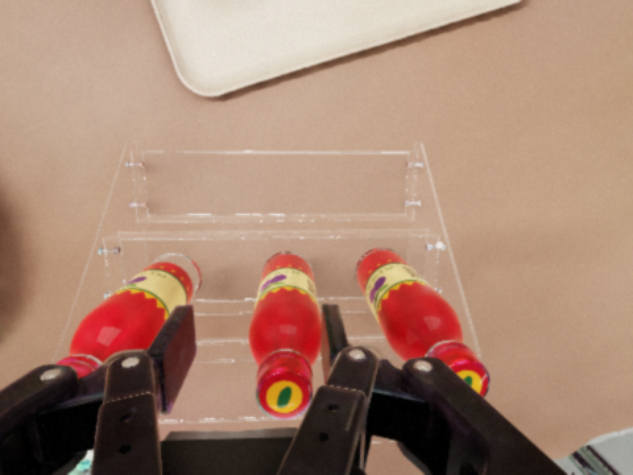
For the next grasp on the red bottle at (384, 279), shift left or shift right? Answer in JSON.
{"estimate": "right"}
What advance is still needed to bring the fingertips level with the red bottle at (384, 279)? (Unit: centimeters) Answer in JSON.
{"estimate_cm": 12.2}
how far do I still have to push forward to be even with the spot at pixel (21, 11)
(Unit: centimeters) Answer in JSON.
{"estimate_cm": 28.9}
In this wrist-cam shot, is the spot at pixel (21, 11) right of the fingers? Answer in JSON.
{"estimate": false}
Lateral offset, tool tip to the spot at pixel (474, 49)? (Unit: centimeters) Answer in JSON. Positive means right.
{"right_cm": 21.2}
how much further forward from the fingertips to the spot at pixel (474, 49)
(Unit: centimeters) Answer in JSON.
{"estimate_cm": 28.3}
